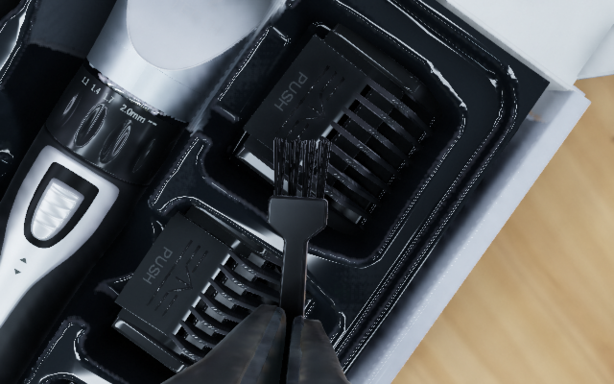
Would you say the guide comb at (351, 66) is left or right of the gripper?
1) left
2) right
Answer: 2
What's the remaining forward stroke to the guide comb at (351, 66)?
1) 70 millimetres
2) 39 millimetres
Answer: 1
